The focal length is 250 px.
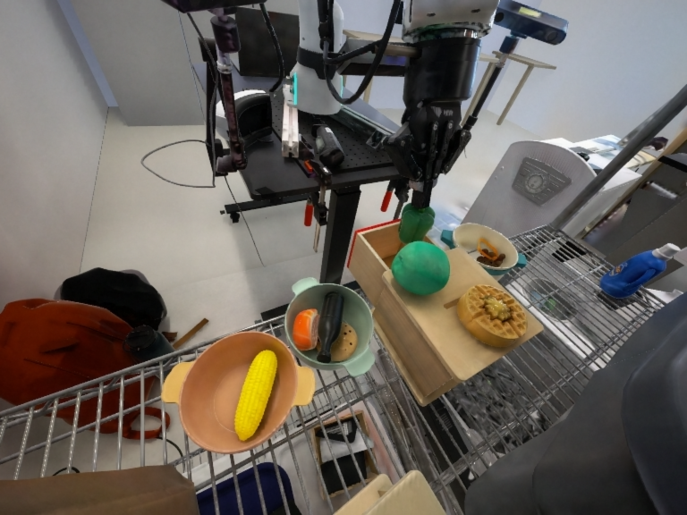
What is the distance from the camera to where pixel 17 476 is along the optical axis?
0.782ft

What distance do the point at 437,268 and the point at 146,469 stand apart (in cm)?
32.7

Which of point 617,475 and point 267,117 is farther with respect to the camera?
point 267,117

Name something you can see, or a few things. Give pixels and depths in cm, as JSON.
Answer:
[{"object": "sage green bowl", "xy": [363, 327], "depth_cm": 36.7}, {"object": "green pepper", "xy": [419, 218], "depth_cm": 34.8}, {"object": "black toy bottle", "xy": [329, 311], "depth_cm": 34.2}]

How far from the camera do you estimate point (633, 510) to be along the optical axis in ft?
0.371

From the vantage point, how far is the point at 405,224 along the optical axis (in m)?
0.357

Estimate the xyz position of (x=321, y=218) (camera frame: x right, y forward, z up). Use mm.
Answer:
(-54, 623, 96)

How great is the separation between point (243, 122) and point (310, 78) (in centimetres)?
23.5

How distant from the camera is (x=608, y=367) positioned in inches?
8.72

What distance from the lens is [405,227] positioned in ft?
1.184

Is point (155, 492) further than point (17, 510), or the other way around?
point (155, 492)

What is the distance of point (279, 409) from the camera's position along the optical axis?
11.64 inches

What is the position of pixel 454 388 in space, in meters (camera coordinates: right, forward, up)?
(0.363, 0.819, -0.427)

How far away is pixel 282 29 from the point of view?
3.151 feet

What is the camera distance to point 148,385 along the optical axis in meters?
0.832

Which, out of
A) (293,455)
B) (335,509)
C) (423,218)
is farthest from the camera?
(335,509)

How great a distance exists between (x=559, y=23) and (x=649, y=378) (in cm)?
74.1

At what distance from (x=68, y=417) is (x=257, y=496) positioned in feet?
1.895
